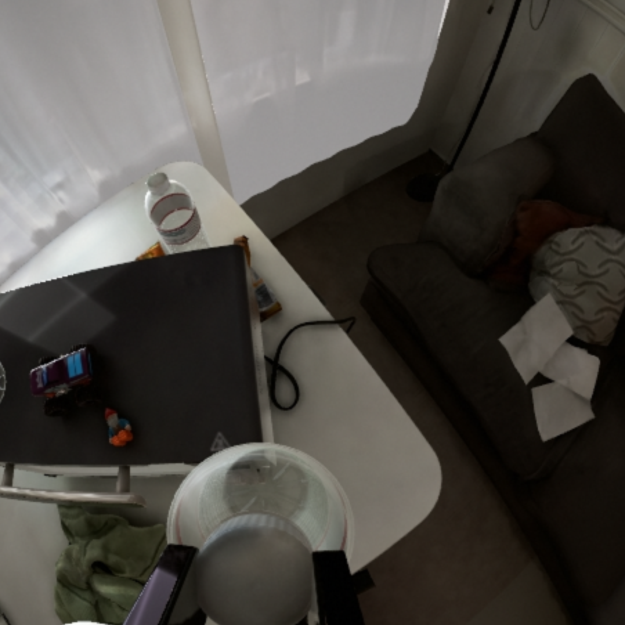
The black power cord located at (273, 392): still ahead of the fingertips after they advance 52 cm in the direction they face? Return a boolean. false
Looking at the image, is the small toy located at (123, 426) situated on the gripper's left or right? left
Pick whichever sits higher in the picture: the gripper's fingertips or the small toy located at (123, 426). the small toy located at (123, 426)
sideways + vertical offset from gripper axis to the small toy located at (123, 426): left: 13.1 cm and down: 1.3 cm
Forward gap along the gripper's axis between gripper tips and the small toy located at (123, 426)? 21.0 cm
